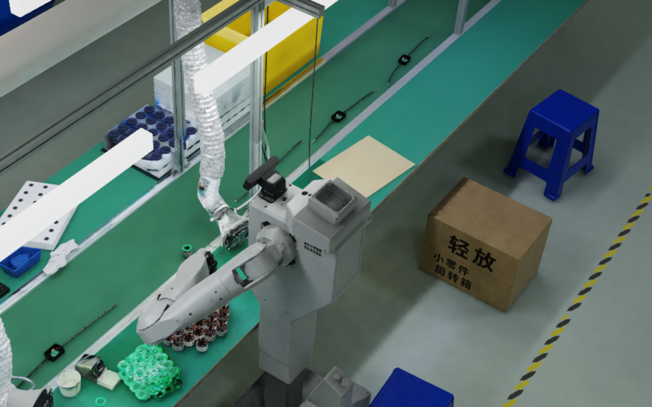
Could you figure out which of the spot at pixel [68, 116] and the foam trays at [150, 165] is farther away?
The foam trays at [150, 165]

distance from camera to the beige sheet at [373, 165]? Roughly is fine.
5.0 m

Say the depth of the spot at pixel [319, 285]. Roughly is fine.
3.7 m

Tell me the distance from the viewpoint to the black module at [55, 354]. Roughly is fine.
4.0 m

I need the actual distance from the black module at [55, 354] to the silver flexible duct at [212, 170], not the on-screen one. Roughly is fine.
1.0 m

